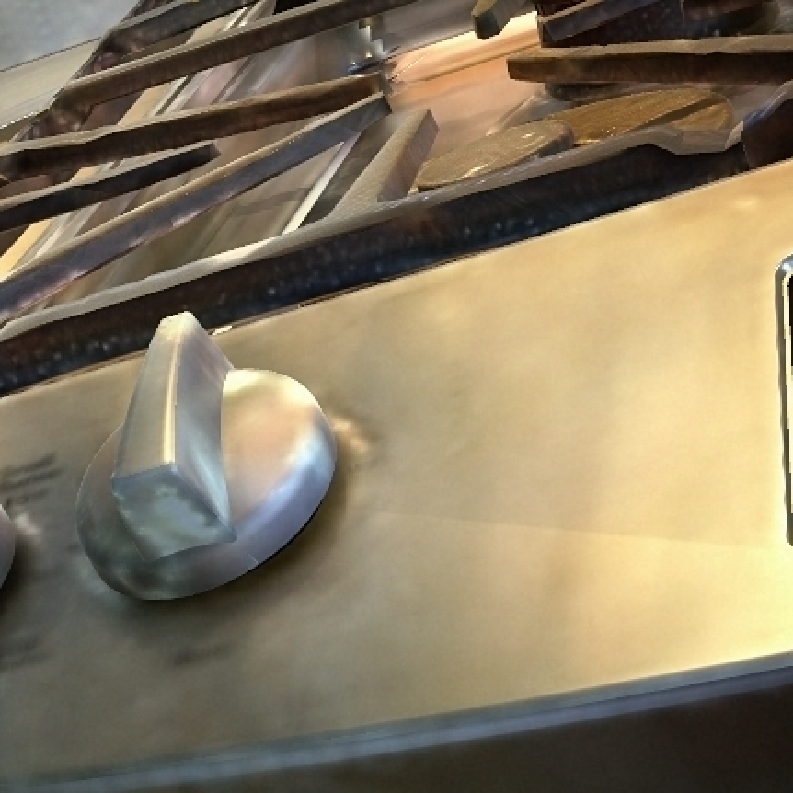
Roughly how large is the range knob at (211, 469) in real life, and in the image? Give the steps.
Actual size ≈ 5.2 cm
Opposite edges: (148, 599), (261, 369)
Size in the image = √((261 − 148)² + (599 − 369)²) = 256 px
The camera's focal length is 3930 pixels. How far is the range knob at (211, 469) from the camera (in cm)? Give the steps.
Depth = focal length × actual size / size in the image = 3930 × 5.2 / 256 = 79.8 cm
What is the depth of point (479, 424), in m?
0.74
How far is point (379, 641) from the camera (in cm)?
71.0
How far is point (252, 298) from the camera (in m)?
0.81
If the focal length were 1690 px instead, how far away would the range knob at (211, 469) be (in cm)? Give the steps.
Depth = focal length × actual size / size in the image = 1690 × 5.2 / 256 = 34.3 cm
